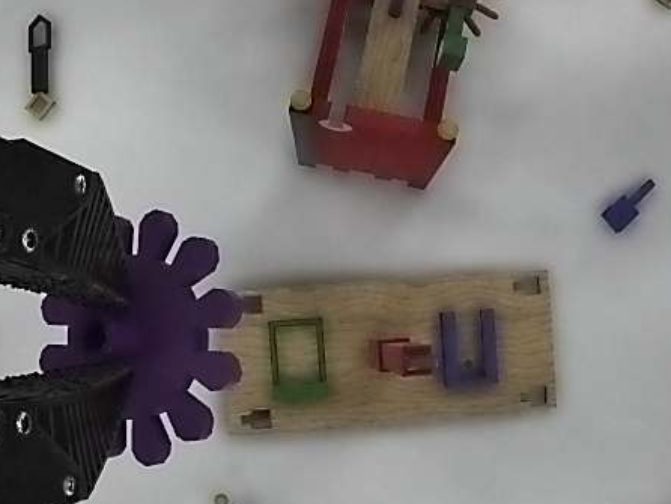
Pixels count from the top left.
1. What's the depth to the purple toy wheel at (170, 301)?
approximately 19.9cm
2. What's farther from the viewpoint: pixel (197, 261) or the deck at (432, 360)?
the deck at (432, 360)
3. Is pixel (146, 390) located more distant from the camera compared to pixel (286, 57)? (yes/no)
no
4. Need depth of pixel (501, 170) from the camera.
approximately 40.7cm
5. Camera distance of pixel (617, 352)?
approximately 39.5cm
